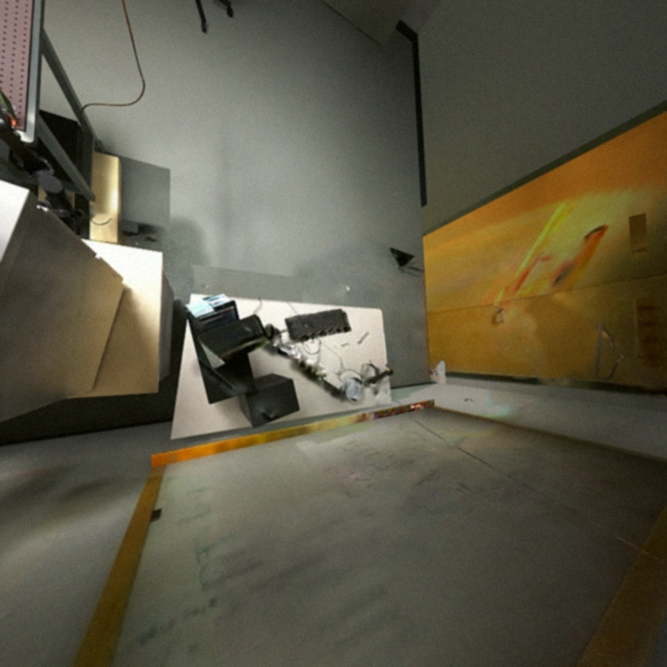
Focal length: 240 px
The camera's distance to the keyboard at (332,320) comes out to 170.2 centimeters.
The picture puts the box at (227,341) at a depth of 89.2 centimeters.
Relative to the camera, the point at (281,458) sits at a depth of 107.4 centimeters.
